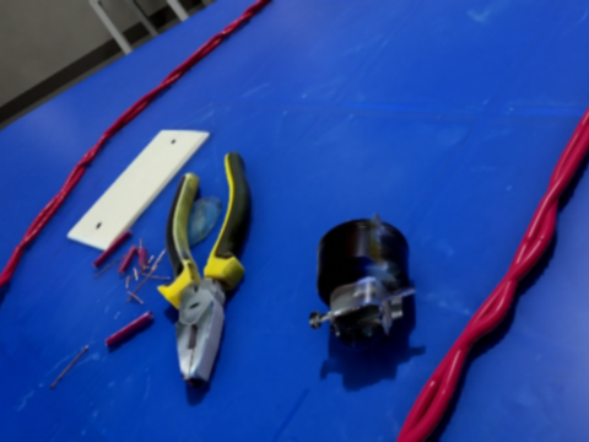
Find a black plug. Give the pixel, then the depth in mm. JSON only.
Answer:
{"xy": [363, 308], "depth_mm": 213}

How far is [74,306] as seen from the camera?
1.180 feet

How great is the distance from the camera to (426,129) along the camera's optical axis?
300 mm

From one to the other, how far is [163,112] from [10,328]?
8.55 inches

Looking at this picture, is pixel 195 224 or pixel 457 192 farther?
pixel 195 224

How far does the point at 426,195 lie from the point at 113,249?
0.21 metres

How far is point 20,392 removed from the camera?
32.6 cm

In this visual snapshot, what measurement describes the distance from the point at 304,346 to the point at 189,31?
1.573 ft

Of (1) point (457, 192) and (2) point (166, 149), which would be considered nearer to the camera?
(1) point (457, 192)

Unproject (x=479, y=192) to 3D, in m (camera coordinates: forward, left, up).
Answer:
(0.250, -0.081, 0.013)

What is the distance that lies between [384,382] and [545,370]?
56 millimetres

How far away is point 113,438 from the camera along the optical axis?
263 millimetres

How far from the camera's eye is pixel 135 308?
0.32 meters

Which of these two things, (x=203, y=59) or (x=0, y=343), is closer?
(x=0, y=343)

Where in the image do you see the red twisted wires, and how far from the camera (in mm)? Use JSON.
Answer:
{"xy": [582, 136], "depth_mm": 233}

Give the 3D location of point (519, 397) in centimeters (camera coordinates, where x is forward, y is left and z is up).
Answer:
(18.2, -7.1, -5.6)

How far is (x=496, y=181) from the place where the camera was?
250mm

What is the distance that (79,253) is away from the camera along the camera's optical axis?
40.5 centimetres

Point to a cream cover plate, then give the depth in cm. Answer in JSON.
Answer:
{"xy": [160, 156], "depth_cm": 43.7}

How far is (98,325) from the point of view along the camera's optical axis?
331mm
